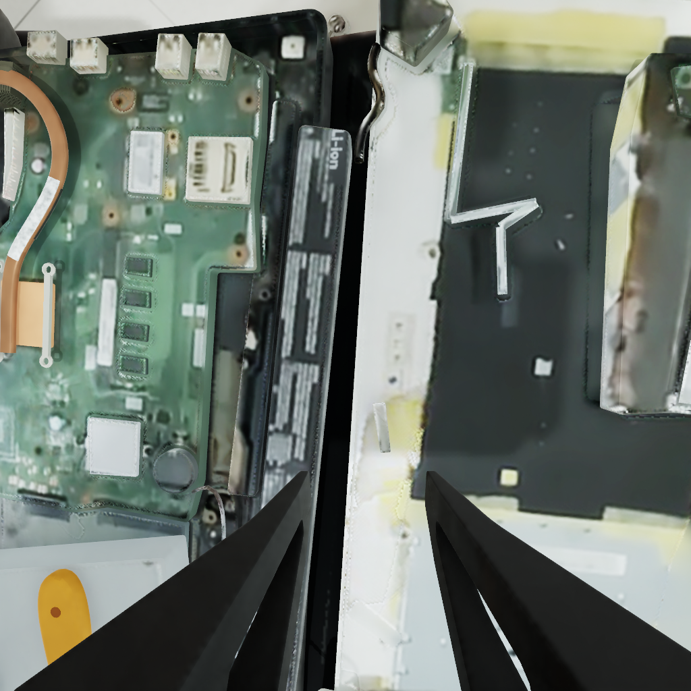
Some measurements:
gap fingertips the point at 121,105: 0.188 m
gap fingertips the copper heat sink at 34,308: 0.165 m
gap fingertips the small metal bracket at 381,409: 0.036 m
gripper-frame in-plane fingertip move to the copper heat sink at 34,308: 0.150 m to the left, then 0.049 m up
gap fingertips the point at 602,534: 0.115 m
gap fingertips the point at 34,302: 0.166 m
